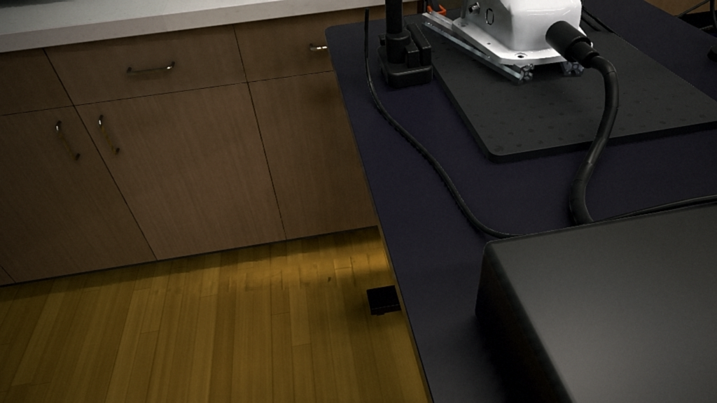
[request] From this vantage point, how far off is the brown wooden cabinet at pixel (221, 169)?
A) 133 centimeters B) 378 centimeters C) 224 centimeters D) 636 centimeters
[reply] A) 133 centimeters
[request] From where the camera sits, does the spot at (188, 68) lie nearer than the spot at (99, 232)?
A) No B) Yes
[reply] B) Yes
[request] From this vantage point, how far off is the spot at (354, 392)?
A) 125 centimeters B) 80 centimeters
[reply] A) 125 centimeters
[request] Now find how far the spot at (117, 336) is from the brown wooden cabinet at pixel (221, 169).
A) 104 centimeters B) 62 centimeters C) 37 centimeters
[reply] B) 62 centimeters
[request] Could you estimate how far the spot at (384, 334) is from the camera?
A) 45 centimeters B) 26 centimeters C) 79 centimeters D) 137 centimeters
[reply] D) 137 centimeters
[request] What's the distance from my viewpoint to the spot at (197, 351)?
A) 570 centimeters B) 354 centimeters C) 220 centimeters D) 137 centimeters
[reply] D) 137 centimeters
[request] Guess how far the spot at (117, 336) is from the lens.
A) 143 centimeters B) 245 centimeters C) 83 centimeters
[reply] A) 143 centimeters
